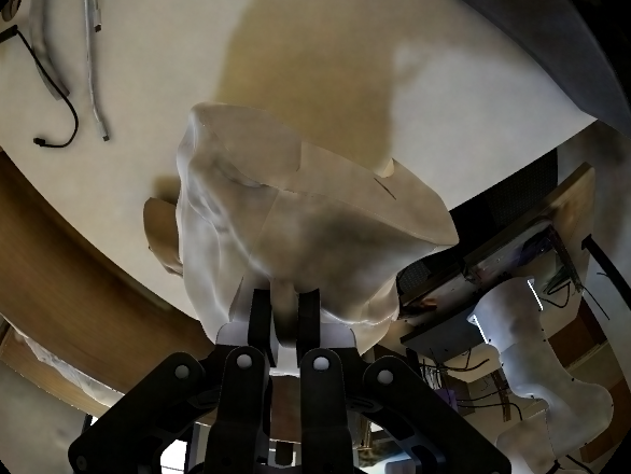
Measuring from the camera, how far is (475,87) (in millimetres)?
217

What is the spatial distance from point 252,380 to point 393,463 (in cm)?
76.9

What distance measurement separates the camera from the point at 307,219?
0.251 ft

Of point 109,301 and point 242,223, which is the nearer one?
point 242,223

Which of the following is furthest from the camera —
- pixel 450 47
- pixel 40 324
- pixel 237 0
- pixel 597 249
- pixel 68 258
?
pixel 597 249

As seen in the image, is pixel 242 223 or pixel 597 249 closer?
pixel 242 223

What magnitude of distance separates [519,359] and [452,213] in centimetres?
39.9

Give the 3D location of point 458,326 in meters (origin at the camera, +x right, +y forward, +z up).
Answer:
(0.349, 0.544, -0.218)

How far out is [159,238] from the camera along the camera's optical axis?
0.786 ft

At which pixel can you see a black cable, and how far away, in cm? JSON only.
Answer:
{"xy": [42, 141], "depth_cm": 19.7}

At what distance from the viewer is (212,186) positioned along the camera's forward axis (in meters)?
0.09

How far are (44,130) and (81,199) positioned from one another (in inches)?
4.84

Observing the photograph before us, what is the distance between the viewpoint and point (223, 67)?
0.20 m

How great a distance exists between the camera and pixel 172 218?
0.860 ft

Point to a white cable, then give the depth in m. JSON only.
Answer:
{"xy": [103, 133], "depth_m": 0.215}

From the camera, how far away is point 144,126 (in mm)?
227

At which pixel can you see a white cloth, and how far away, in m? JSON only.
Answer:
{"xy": [228, 245], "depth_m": 0.091}

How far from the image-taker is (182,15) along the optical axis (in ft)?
0.52

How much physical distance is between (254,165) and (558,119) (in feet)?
1.37

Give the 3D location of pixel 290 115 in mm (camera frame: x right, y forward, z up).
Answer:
(-24, 240, 121)
